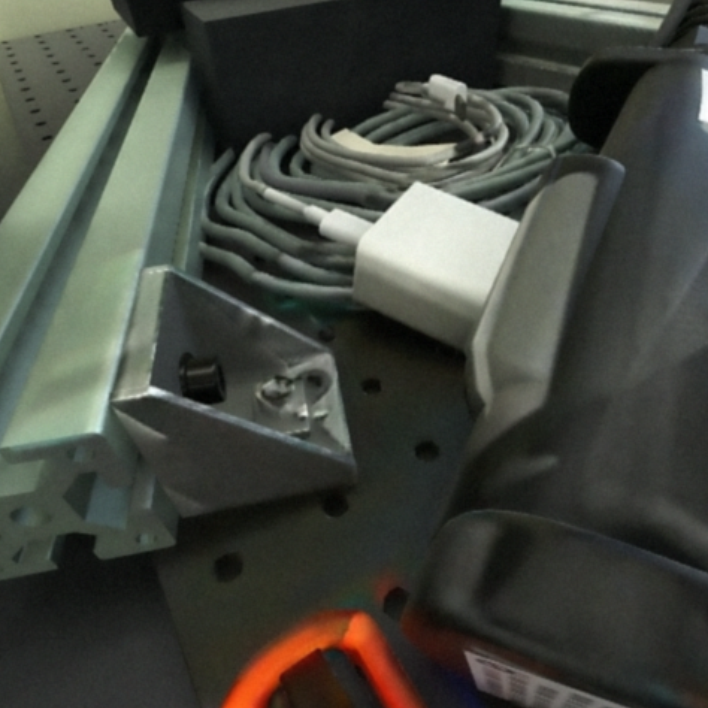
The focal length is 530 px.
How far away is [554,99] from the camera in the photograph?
23.8cm

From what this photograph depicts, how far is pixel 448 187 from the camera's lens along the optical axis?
185 millimetres

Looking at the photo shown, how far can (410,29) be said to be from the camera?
0.773ft

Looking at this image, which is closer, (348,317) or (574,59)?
(348,317)

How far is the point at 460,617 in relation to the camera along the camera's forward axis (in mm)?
58

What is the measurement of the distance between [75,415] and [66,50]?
449 millimetres

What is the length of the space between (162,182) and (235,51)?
0.305ft

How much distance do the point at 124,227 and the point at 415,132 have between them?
0.16 m

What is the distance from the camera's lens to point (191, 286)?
4.78 inches

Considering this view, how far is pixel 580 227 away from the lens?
0.321ft

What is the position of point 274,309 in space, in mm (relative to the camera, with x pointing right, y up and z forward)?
(-25, 14, 169)

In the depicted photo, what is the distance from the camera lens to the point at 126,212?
0.454 ft

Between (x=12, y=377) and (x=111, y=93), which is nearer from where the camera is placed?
(x=12, y=377)

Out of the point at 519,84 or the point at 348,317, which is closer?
the point at 348,317

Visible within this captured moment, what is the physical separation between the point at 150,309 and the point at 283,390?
3.5 centimetres

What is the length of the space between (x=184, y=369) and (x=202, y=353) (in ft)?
0.08

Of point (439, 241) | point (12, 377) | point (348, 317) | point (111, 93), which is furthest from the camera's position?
point (111, 93)

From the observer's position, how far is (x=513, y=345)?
8.4 centimetres

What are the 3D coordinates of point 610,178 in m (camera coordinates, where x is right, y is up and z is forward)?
(0.053, 0.036, 0.106)

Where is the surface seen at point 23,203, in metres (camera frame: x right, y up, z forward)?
(-0.088, 0.040, 0.147)

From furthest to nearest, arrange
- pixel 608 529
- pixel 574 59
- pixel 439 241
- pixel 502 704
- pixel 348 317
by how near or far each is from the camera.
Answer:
pixel 574 59, pixel 348 317, pixel 439 241, pixel 502 704, pixel 608 529

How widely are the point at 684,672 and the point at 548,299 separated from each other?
0.06 metres

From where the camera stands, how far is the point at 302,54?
0.22 meters
